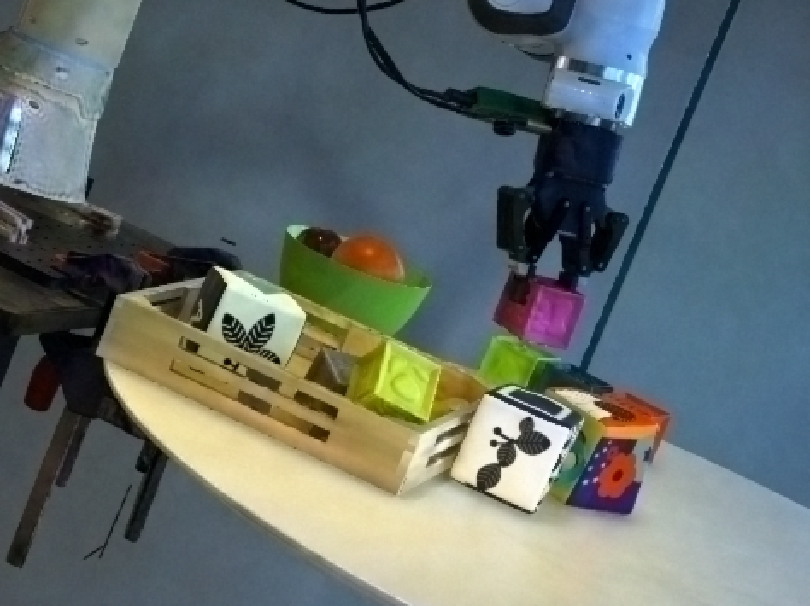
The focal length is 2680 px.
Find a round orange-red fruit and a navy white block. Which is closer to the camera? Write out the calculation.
Round orange-red fruit: at (352, 255), depth: about 252.2 cm
Navy white block: at (518, 460), depth: about 222.3 cm
Comparison: 222.3 < 252.2
Closer to the camera: navy white block
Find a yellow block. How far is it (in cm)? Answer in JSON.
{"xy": [390, 383], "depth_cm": 214.4}
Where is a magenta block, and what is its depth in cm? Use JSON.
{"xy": [534, 325], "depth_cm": 244.1}
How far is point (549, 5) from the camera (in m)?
2.419
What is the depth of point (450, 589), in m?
1.941
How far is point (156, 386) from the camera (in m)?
2.185
